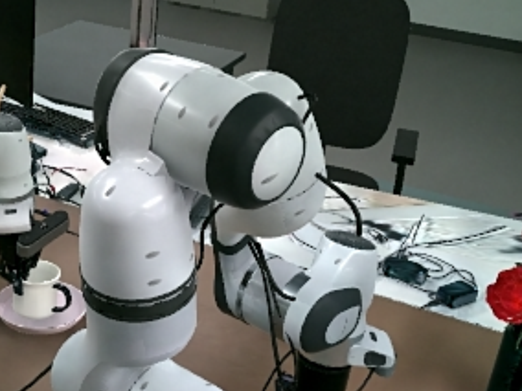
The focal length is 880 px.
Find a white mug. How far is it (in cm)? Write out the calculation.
Location: (45, 298)
Opposite edges: (22, 315), (58, 279)
Span in pixels = √((58 - 22)² + (315 - 279)²) = 51 px
Real span ≈ 10.1 cm
Distance from the camera = focal length · real span / span in pixels = 880 · 10.1 / 51 = 174.3 cm
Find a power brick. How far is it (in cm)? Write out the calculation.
Location: (403, 270)
Opposite edges: (382, 264), (426, 276)
Span in pixels = √((426 - 382)² + (276 - 264)²) = 46 px
Real span ≈ 9.6 cm
Distance from the camera = focal length · real span / span in pixels = 880 · 9.6 / 46 = 183.7 cm
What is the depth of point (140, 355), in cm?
84.7
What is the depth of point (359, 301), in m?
1.113
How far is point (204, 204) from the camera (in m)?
2.261
